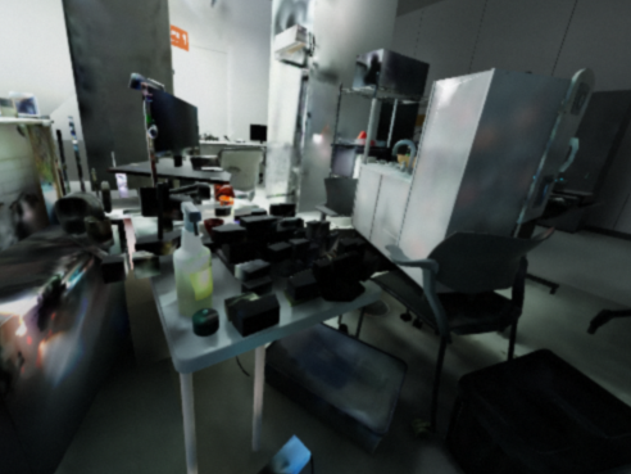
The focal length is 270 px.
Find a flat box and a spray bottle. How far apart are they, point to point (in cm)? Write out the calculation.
Flat box: at (355, 386), depth ≈ 104.0 cm
Spray bottle: at (193, 292), depth ≈ 63.2 cm
Gap in the image plane ≈ 67.3 cm
Depth gap = 104.0 - 63.2 = 40.8 cm
Straight-line distance = √(gap in the image plane² + depth gap²) = √(67.3² + 40.8²) = 78.7 cm
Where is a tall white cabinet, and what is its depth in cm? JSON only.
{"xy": [476, 192], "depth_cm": 91.3}
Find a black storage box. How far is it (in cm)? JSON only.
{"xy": [613, 436], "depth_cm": 78.2}
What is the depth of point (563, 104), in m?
0.852
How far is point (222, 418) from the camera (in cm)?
102.6
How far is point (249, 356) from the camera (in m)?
1.316
